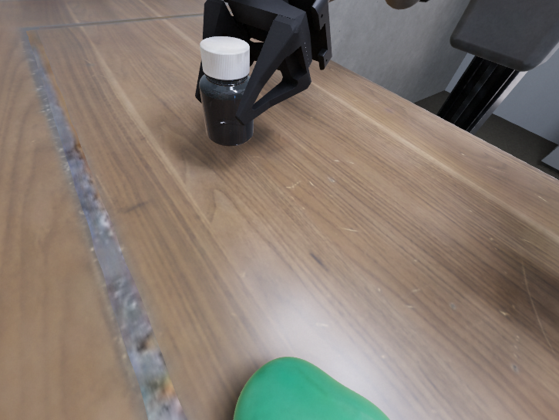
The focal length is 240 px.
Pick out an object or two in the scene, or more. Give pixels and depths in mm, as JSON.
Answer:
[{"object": "medicine bottle", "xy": [220, 124], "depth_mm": 203}]

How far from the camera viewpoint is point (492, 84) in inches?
22.82

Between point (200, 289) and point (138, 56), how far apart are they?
44.5 centimetres

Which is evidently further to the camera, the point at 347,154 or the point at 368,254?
the point at 347,154

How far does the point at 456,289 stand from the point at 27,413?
11.40 inches

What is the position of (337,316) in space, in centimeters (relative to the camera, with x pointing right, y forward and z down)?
(4.1, 18.1, 7.4)

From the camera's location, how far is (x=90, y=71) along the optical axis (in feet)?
1.169

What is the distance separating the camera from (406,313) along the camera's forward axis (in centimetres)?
18.8

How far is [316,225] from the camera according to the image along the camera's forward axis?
0.227 metres

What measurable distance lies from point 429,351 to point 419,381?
2.1cm

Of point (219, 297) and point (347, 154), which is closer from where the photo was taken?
point (219, 297)

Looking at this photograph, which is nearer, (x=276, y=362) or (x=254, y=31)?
(x=276, y=362)

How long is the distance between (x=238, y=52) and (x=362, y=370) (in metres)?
0.232

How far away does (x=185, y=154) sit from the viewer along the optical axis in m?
0.265

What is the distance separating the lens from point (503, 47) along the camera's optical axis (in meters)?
0.447

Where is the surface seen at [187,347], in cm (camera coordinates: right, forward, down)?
(-6.0, 15.9, 8.6)

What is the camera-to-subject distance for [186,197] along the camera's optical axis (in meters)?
0.230

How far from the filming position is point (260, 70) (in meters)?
0.176
